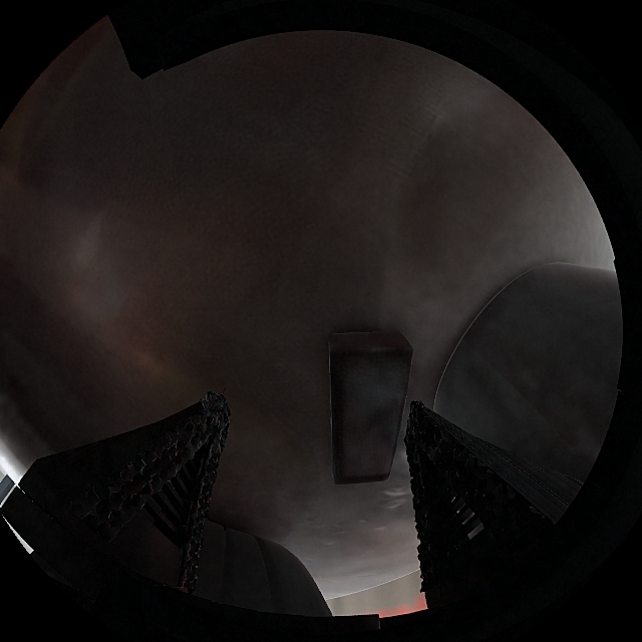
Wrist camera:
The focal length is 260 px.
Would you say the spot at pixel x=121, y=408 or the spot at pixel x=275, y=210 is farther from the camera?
The spot at pixel x=121, y=408.
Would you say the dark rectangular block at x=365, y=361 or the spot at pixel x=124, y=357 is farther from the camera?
The spot at pixel x=124, y=357.
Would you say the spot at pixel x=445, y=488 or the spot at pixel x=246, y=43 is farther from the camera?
The spot at pixel x=246, y=43.
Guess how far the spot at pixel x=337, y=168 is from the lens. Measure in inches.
Approx. 5.7 inches.
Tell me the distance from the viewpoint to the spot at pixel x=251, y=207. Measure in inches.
Approx. 6.0 inches.
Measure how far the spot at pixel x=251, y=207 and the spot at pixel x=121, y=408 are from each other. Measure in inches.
Approx. 10.3 inches.
